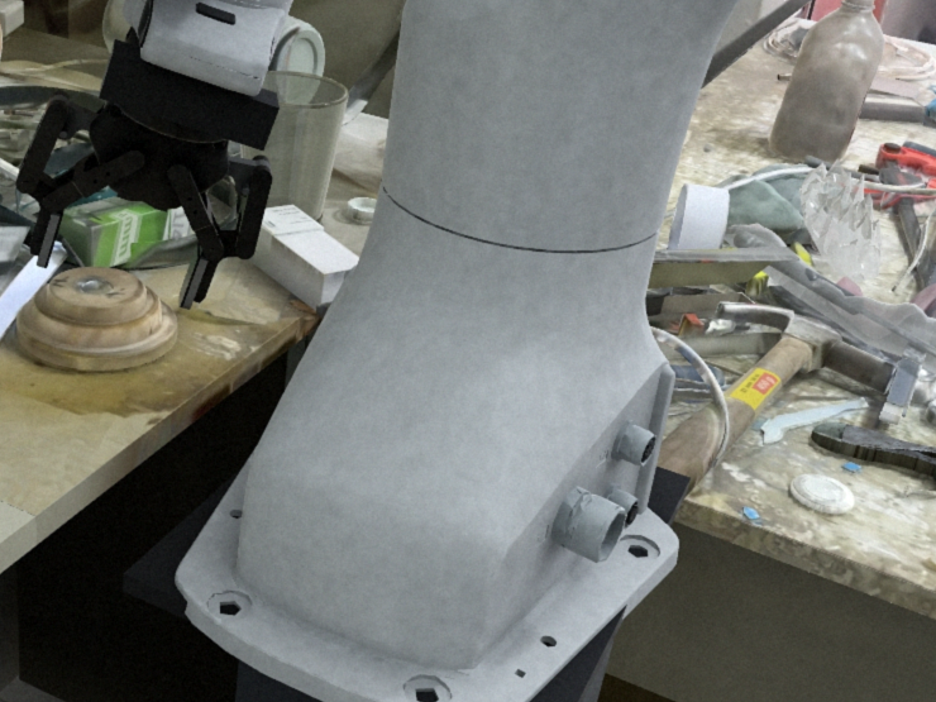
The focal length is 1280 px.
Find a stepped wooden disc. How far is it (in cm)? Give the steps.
Location: (142, 330)
Opposite edges: (16, 319), (177, 319)
Span in the image = 177 − 16 = 161 px
True span ≈ 9.6 cm
Distance = focal length × true span / span in the image = 1280 × 9.6 / 161 = 76.3 cm
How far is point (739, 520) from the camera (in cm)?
79.6
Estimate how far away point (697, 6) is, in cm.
41.5
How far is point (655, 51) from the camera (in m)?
0.42
